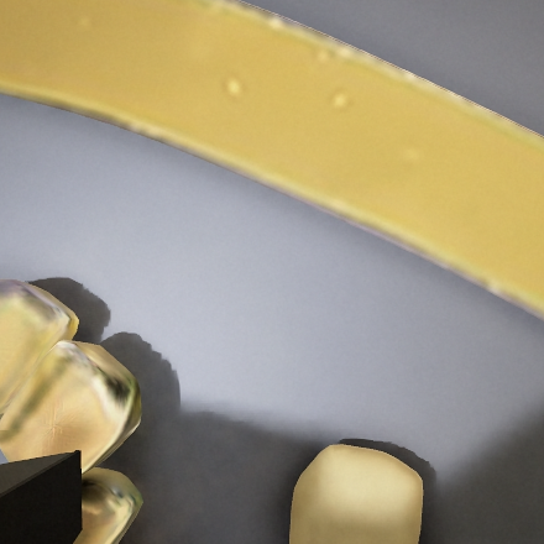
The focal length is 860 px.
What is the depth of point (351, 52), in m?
0.150
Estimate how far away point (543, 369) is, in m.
0.148
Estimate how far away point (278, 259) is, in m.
0.149
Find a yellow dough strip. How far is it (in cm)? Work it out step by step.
Position in the image: (125, 59)
Endpoints: (359, 228), (425, 79)
Size in the image = √((425 - 359)² + (228 - 79)²) = 163 px
Physical size ≈ 2.9 cm
Distance = focal length × physical size / size in the image = 860 × 2.9 / 163 = 15.3 cm
